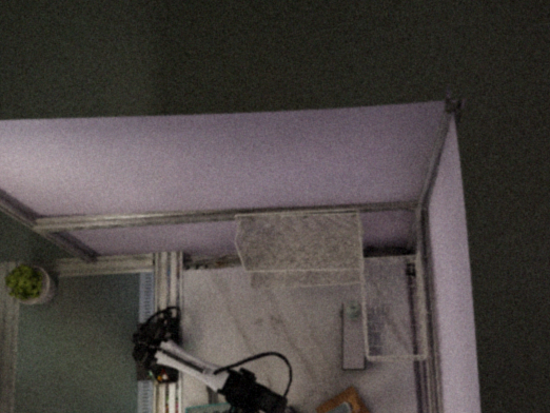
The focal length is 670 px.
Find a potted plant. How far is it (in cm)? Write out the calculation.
Location: (31, 286)
Opposite edges: (5, 279), (55, 290)
Size in pixels = √((55 − 5)² + (290 − 279)²) = 51 px
True size ≈ 14.7 cm
Distance from the camera = focal length × true size / size in pixels = 670 × 14.7 / 51 = 193.1 cm
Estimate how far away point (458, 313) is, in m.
1.289
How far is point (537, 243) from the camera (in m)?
2.852
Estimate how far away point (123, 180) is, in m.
1.530
